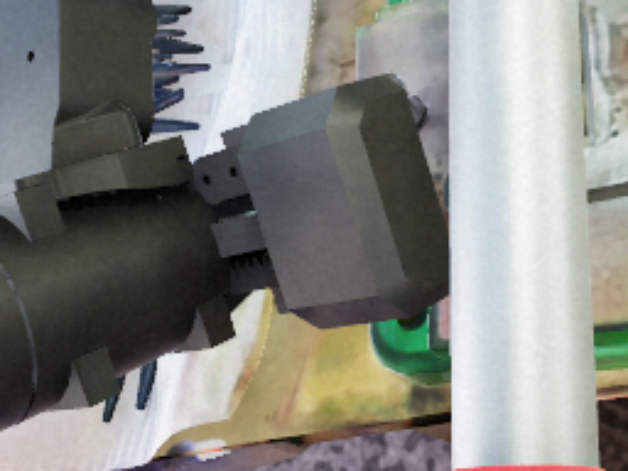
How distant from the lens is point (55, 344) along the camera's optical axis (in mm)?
269

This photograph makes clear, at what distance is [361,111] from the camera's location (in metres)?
0.26

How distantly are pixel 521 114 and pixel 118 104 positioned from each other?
19.7 cm

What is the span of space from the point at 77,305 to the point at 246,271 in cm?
5.5

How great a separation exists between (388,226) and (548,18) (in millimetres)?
145

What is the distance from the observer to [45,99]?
0.29m

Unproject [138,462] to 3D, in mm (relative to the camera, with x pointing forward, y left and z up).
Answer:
(494, 78, -103)

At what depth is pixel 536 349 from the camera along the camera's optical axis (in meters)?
0.11

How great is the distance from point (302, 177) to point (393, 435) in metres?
0.81

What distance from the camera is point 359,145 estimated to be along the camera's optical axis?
0.26 meters

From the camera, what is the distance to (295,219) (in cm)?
27.3

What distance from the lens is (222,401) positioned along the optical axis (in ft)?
1.44

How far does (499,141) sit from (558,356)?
2.4 cm

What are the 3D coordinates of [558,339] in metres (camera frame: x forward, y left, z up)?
(0.106, -0.025, -0.011)

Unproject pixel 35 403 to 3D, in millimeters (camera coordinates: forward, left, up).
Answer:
(274, 68, -42)

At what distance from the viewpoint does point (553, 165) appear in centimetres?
11.2

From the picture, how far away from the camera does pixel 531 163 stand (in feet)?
0.36

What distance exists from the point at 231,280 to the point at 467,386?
8.36 inches

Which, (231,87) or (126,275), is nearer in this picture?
(126,275)
